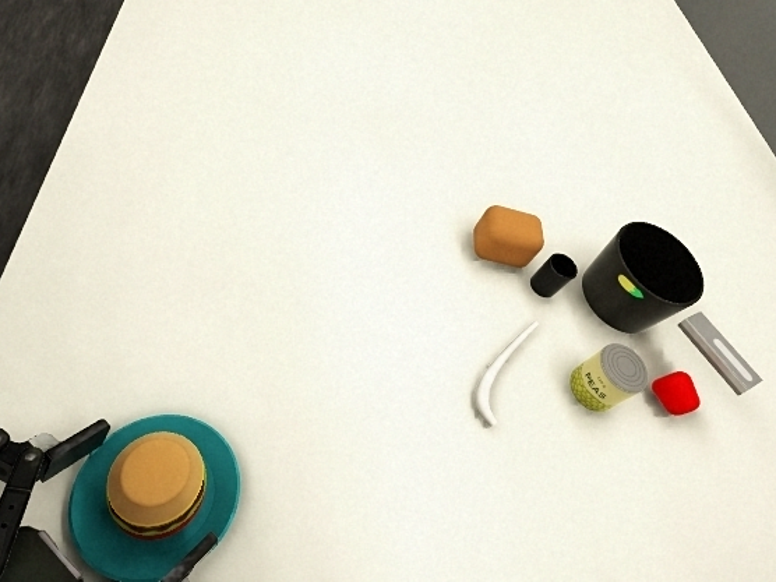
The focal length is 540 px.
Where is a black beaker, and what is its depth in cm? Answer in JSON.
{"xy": [564, 272], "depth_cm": 52.7}
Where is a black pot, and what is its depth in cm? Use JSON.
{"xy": [646, 257], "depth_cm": 56.4}
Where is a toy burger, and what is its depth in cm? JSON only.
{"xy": [170, 480], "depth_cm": 29.1}
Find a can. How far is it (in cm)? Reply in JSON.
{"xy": [609, 380], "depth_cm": 43.9}
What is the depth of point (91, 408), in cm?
35.9
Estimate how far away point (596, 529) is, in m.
0.413
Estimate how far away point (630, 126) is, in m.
0.771
